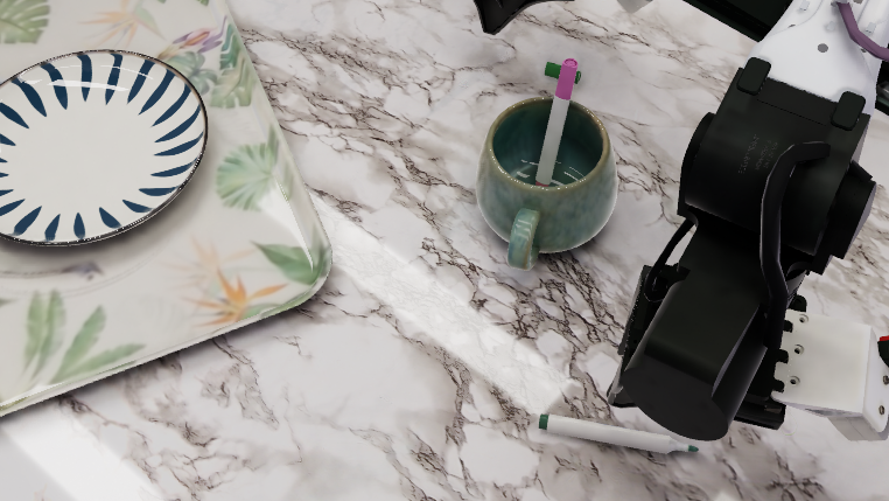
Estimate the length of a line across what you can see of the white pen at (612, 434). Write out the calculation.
Actual size ~ 11.3 cm
Edge pixels: (539, 421), (698, 450)
Apparent size = sqrt((698 - 539)**2 + (450 - 421)**2) = 162 px
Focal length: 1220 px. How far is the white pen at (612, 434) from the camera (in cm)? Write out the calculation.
Depth = focal length * actual size / apparent size = 1220 * 11.3 / 162 = 85.1 cm
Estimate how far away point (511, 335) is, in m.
0.913
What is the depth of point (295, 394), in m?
0.884
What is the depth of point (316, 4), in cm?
112.8
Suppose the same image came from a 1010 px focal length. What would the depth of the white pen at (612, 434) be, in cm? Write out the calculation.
Depth = focal length * actual size / apparent size = 1010 * 11.3 / 162 = 70.5 cm
